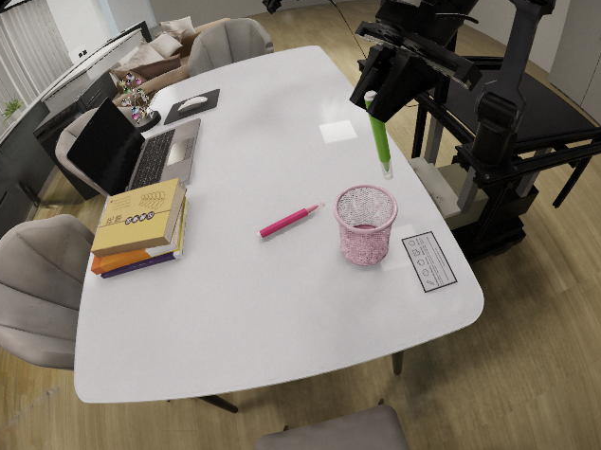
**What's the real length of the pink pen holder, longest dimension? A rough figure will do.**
Estimated 0.12 m.

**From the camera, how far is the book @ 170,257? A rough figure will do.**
Close to 0.46 m.

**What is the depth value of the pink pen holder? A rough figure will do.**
0.36 m.

